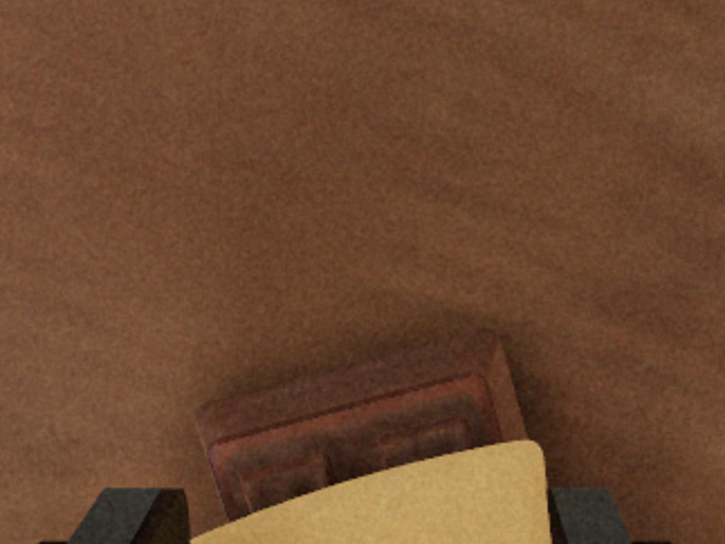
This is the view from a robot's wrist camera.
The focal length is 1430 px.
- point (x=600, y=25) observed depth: 143 millimeters
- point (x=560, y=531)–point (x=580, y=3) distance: 56 millimeters
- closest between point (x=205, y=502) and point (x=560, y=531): point (x=560, y=531)
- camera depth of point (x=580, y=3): 142 millimeters
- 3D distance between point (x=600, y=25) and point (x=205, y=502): 65 millimeters
